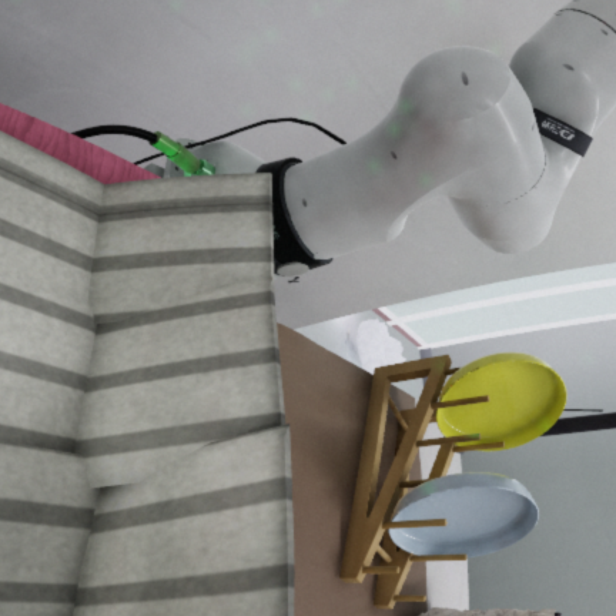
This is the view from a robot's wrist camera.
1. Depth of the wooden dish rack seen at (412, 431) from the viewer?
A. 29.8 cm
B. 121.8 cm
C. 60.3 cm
C.
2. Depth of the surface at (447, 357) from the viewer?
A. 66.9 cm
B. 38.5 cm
A.
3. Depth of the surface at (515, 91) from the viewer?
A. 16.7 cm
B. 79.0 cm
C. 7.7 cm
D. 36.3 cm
D.
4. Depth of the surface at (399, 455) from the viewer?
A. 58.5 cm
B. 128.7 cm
A.
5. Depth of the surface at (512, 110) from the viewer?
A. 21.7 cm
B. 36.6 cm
B.
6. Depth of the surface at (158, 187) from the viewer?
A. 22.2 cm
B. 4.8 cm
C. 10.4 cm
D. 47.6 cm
A.
